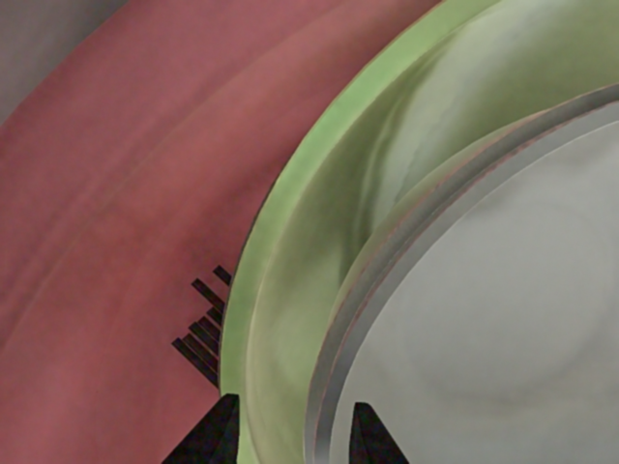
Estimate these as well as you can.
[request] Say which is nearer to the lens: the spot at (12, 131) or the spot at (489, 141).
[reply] Pretty sure it's the spot at (12, 131).
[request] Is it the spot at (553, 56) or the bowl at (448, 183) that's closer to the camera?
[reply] Going with the bowl at (448, 183).
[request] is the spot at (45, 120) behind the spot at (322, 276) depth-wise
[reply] no
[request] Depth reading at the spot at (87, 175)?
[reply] Roughly 0.07m from the viewpoint.
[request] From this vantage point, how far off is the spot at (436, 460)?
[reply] 0.17m, roughly.
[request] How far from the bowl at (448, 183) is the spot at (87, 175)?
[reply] 0.06m or so.
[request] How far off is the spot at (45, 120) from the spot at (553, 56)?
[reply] Roughly 0.13m in a straight line.
